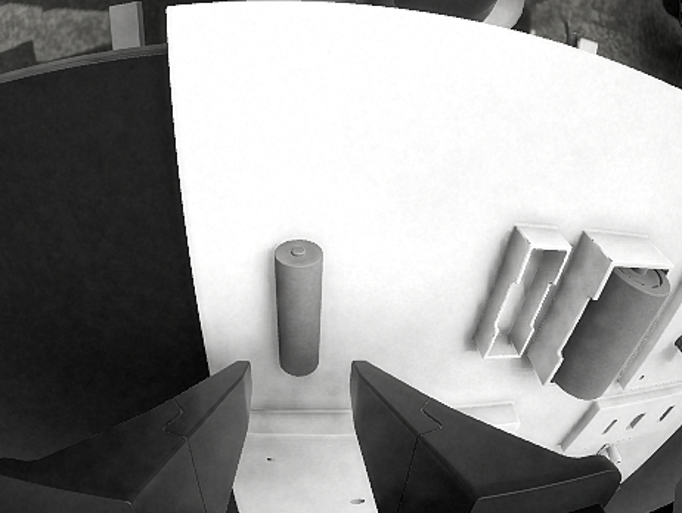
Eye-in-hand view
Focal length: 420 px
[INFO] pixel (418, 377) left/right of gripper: Right.
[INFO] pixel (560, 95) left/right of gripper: Right.
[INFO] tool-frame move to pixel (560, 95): Right by 79 mm, up by 84 mm, forward by 15 mm.
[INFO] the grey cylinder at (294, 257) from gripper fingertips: 34 mm.
